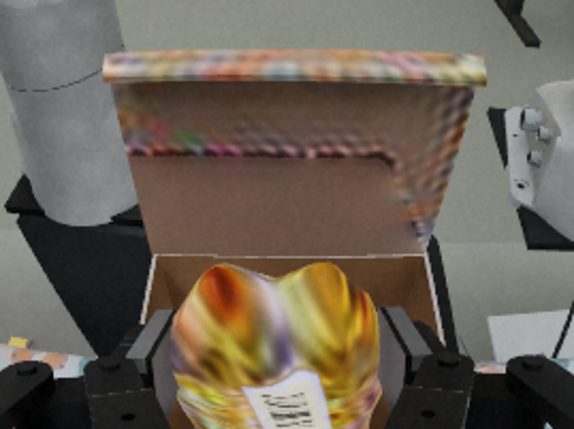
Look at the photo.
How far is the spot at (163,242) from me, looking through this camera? I'd say 17.7cm.
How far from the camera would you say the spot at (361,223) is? Roughly 16.9cm.
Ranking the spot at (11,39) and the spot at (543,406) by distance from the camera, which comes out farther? Looks like the spot at (11,39).
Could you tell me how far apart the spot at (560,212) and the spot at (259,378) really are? About 39.4cm apart.
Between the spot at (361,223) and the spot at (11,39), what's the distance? Roughly 29.8cm.
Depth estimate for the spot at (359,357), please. The camera is 13.4cm from the spot at (359,357).
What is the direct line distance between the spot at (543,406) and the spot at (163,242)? 13.3cm or so.
